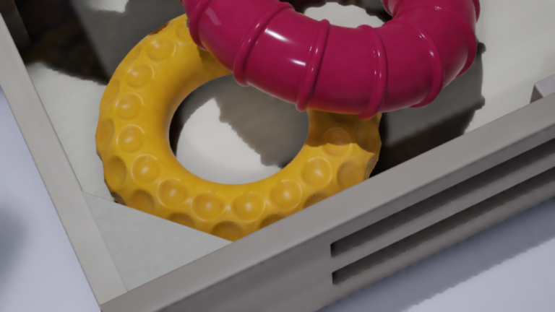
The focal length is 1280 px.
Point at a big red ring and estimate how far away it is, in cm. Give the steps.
Position in the image: (344, 68)
Opposite edges: (216, 59), (474, 59)
Apparent size = 474 − 216 = 258 px
Real size ≈ 7.9 cm
Depth = focal length × real size / apparent size = 1280 × 7.9 / 258 = 39.2 cm
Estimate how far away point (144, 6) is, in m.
0.432
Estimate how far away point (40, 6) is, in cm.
43.5
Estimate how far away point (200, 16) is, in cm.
37.0
